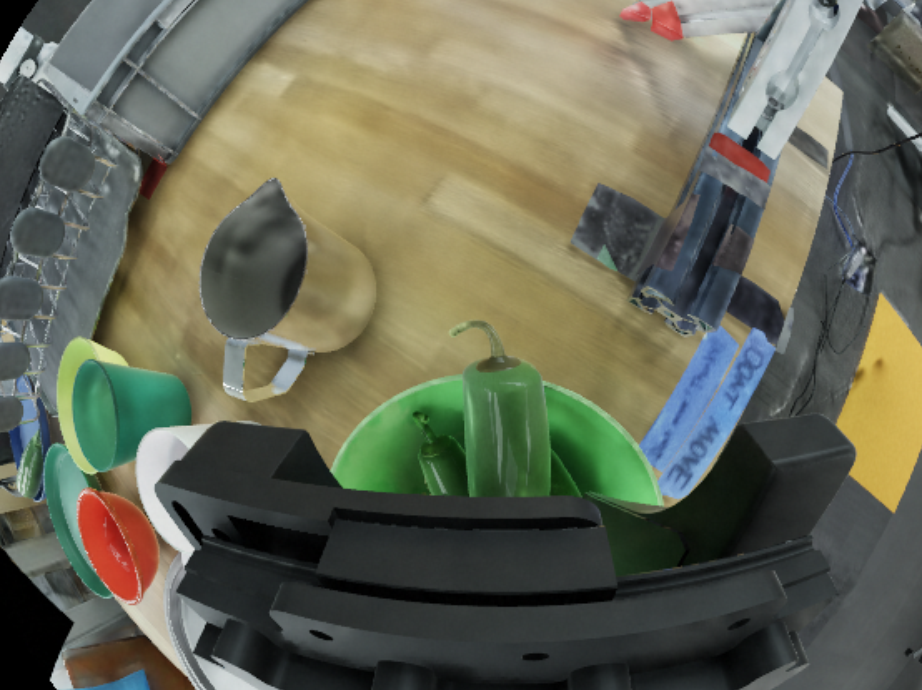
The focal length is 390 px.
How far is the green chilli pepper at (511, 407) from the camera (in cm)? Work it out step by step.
True size ≈ 3.0 cm
Endpoints: (464, 413), (545, 403)
Size in the image = √((545 − 464)² + (413 − 403)²) = 82 px
Depth = focal length × true size ÷ size in the image = 390 × 3.0 ÷ 82 = 14.3 cm
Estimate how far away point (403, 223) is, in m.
0.239
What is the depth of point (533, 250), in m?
0.234
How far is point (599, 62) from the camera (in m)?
0.244
